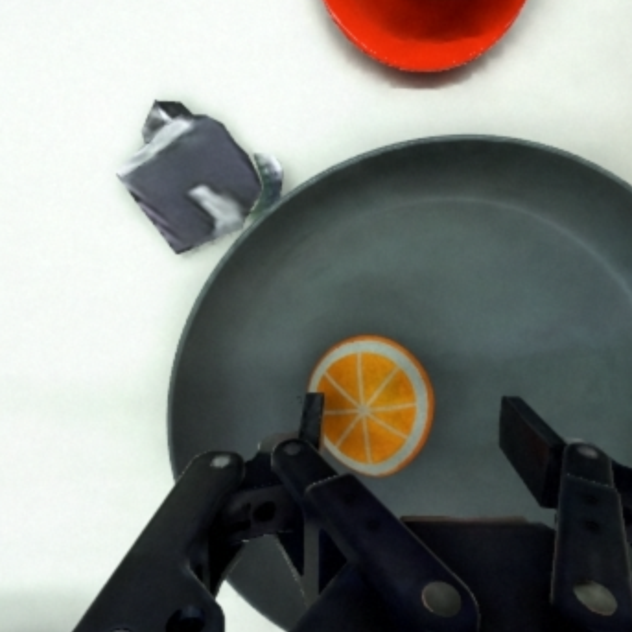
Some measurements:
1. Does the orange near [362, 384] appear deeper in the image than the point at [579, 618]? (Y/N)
Y
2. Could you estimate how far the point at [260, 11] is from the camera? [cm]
17.3 centimetres
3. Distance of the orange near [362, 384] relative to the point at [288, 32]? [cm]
15.9 centimetres
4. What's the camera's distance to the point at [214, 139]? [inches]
7.1 inches
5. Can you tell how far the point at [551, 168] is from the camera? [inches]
6.1 inches
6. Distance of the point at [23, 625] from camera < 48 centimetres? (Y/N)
Y
